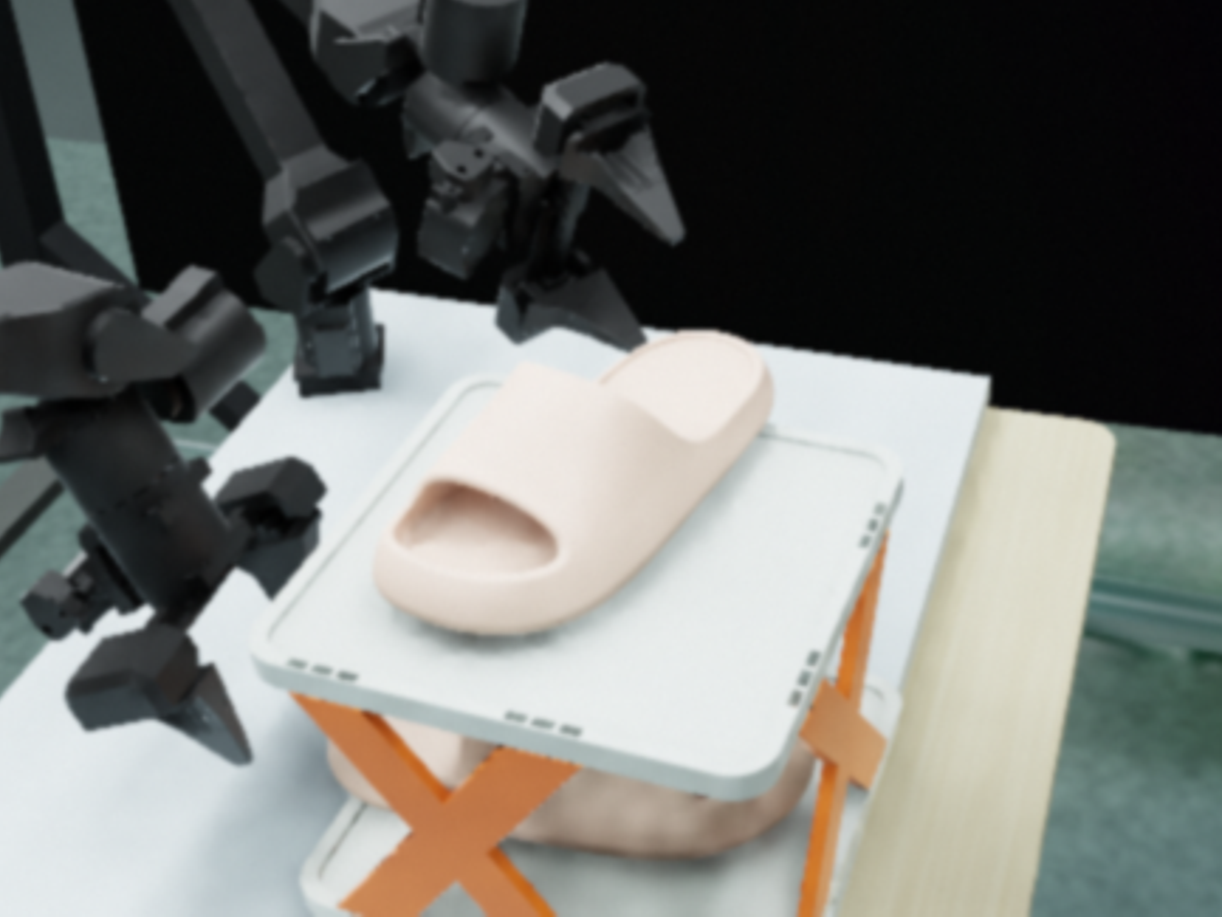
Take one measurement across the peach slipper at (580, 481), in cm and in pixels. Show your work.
Actual size ≈ 10.9 cm
Endpoints: (488, 403), (660, 550)
Size in the image = √((660 - 488)² + (550 - 403)²) = 226 px
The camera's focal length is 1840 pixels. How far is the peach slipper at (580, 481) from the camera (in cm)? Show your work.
Depth = focal length × actual size / size in the image = 1840 × 10.9 / 226 = 88.7 cm
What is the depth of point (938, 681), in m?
1.076
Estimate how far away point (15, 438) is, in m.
0.904
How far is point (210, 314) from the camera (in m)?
0.979
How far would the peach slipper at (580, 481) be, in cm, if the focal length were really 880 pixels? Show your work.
Depth = focal length × actual size / size in the image = 880 × 10.9 / 226 = 42.4 cm
